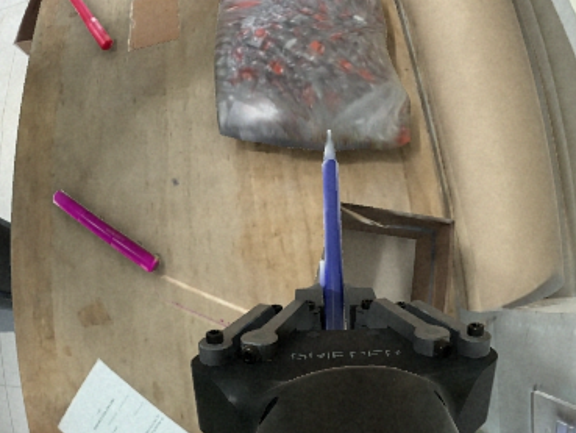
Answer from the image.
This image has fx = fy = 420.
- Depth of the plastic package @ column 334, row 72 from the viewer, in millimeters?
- Roughly 354mm.
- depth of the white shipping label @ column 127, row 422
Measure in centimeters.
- Close to 35.7cm.
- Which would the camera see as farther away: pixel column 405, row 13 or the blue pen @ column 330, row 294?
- pixel column 405, row 13
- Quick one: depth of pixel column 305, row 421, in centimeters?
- Close to 7.3cm.
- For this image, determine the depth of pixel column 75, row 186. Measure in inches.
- Depth: 15.8in.
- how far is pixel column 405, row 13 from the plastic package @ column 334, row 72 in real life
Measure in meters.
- Estimated: 0.172m.
